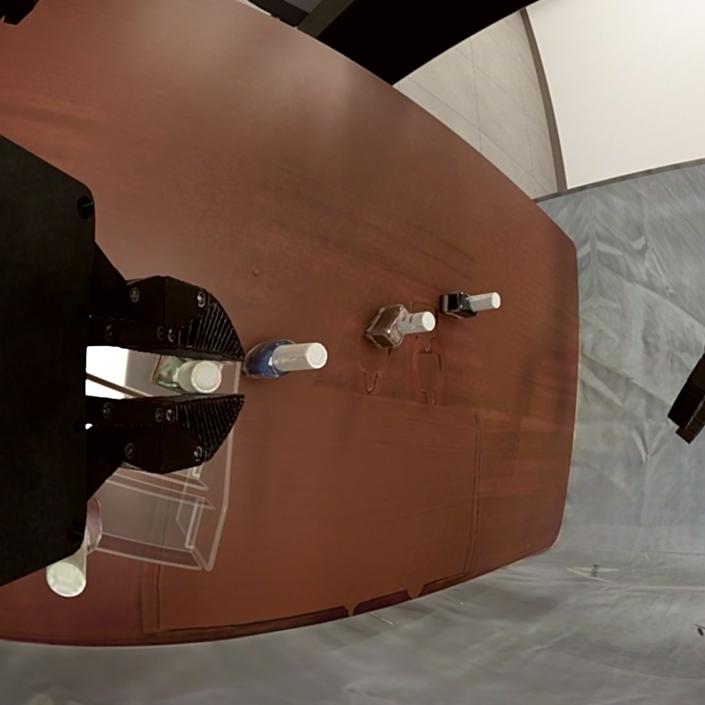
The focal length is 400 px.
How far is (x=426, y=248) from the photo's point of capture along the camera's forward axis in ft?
1.390

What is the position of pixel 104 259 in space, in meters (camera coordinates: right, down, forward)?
(-0.071, -0.027, 0.097)

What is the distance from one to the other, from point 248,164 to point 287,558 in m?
0.334

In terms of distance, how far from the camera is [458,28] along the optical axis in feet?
1.273

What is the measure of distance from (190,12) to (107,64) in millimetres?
107

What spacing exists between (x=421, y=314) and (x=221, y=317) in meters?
0.191

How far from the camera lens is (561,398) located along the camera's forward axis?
628 mm

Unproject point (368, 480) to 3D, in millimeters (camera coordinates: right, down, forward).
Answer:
(15, 121, 360)

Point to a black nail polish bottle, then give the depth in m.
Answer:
[460,309], 0.404 m

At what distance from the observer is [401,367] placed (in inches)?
15.42

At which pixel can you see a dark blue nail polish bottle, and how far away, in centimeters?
(257,356), 27.2 centimeters

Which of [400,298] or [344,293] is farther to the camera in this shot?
[400,298]

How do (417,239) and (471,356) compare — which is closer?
(417,239)

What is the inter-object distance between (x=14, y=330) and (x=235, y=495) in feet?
0.846

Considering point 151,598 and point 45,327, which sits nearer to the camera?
point 45,327

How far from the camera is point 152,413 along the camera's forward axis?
115mm

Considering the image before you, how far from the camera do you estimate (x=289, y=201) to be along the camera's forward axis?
1.060 feet

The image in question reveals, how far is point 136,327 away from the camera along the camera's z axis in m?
0.108

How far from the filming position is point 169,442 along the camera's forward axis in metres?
0.125
